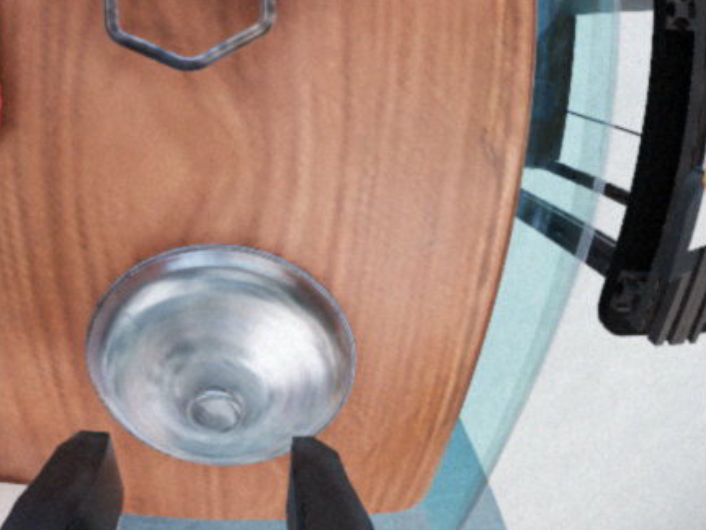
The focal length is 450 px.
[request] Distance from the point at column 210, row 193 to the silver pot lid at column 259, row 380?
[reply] Roughly 59 millimeters.
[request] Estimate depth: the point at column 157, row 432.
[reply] Somewhere near 139 millimeters.
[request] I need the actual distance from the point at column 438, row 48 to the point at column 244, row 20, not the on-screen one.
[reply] roughly 55 millimeters
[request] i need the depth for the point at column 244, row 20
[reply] Roughly 106 millimeters from the viewpoint.
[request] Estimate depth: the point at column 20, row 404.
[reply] Roughly 137 millimeters from the viewpoint.
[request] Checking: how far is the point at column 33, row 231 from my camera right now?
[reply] Roughly 114 millimeters.
